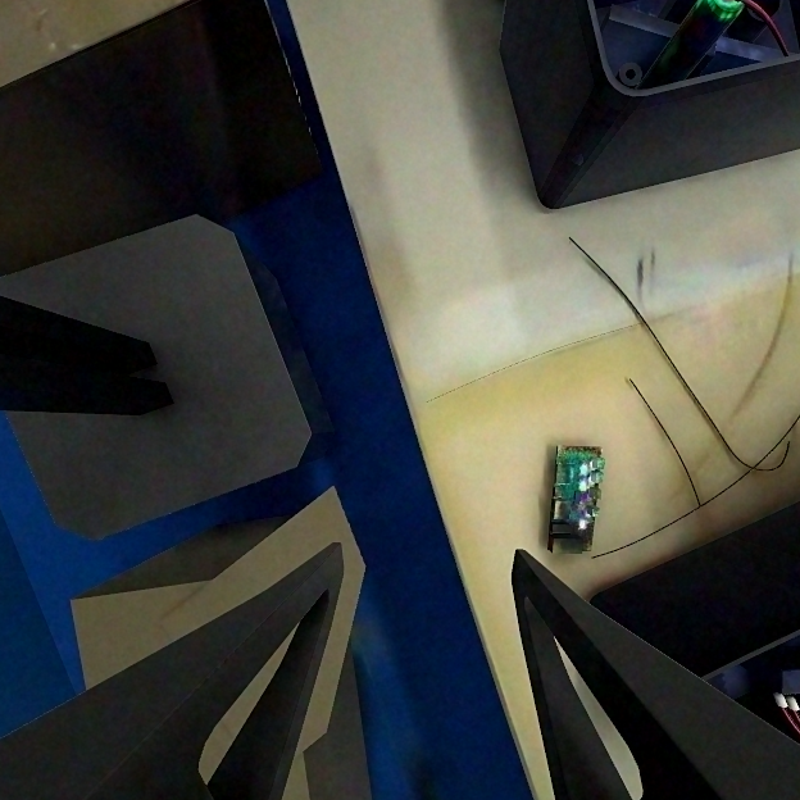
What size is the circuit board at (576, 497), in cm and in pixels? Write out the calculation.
Actual size ≈ 7.7 cm
Edge pixels: (571, 553), (581, 446)
Size in pixels = √((581 − 571)² + (553 − 446)²) = 107 px
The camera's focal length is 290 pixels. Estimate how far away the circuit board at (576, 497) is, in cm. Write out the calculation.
Depth = focal length × actual size ÷ size in pixels = 290 × 7.7 ÷ 107 = 20.9 cm
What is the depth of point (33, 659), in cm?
90.5
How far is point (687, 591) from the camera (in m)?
0.19
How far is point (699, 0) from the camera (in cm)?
12.9
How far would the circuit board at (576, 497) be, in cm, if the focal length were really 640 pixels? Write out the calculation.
Depth = focal length × actual size ÷ size in pixels = 640 × 7.7 ÷ 107 = 46.1 cm
